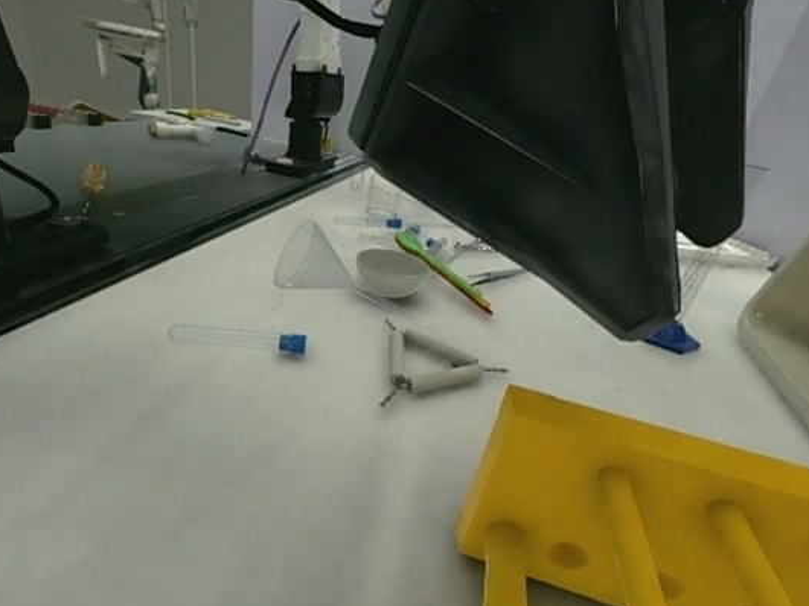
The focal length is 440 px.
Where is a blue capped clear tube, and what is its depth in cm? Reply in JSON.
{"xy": [250, 338], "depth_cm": 27.8}
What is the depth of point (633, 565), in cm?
11.1
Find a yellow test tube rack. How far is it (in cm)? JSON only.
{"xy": [803, 567], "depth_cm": 13.7}
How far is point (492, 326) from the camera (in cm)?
36.9
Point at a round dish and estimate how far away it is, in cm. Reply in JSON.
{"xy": [406, 270], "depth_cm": 41.4}
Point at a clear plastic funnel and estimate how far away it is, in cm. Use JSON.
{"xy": [306, 270], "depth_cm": 33.9}
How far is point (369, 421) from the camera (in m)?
0.243
